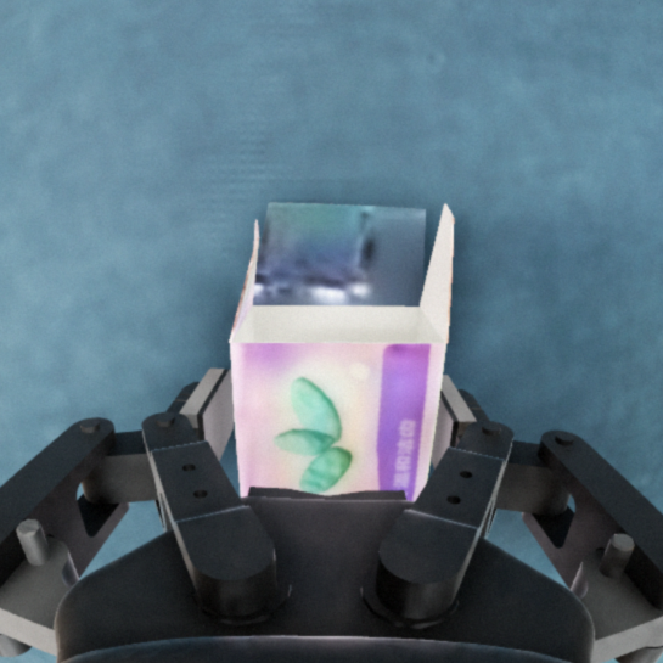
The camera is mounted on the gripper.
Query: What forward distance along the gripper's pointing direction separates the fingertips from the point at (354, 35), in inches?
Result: 0.5 inches
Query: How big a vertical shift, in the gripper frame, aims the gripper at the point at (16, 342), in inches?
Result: 0.7 inches up
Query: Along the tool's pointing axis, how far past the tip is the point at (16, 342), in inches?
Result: 0.5 inches
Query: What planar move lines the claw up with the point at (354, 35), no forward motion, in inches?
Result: 0.4 inches to the right, 4.8 inches up
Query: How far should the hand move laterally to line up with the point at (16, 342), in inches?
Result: 5.0 inches to the left
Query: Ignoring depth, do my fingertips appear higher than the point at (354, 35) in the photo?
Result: no
